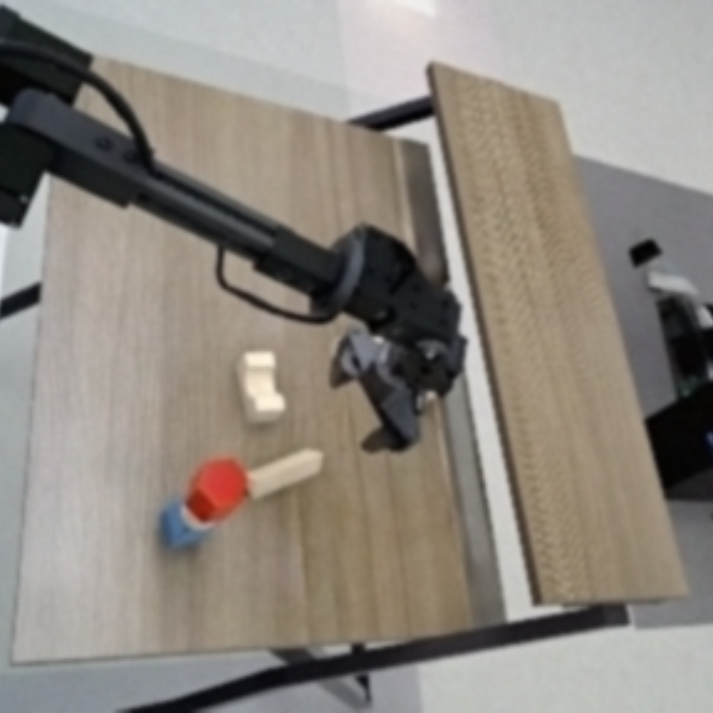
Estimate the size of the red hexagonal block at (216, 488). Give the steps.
Physical size: about 5.0 cm
Edges: (194, 514), (237, 465)
Apparent size = sqrt((237 - 194)^2 + (514 - 465)^2) = 65 px
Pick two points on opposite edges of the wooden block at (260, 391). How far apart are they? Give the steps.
Physical size: about 6.5 cm
Edges: (252, 354), (267, 420)
Apparent size = sqrt((267 - 252)^2 + (420 - 354)^2) = 68 px
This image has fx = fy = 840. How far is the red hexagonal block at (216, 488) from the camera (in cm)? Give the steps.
Depth = focal length * physical size / apparent size = 840 * 5.0 / 65 = 64.6 cm
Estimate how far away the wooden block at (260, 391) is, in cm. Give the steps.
Depth = focal length * physical size / apparent size = 840 * 6.5 / 68 = 80.3 cm
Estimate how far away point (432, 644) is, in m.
0.798
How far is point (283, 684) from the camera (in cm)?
82.0
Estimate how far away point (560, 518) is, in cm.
77.6
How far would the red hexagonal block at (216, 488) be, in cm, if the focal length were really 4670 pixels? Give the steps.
Depth = focal length * physical size / apparent size = 4670 * 5.0 / 65 = 359.2 cm
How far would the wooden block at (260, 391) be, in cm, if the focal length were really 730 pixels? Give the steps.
Depth = focal length * physical size / apparent size = 730 * 6.5 / 68 = 69.8 cm
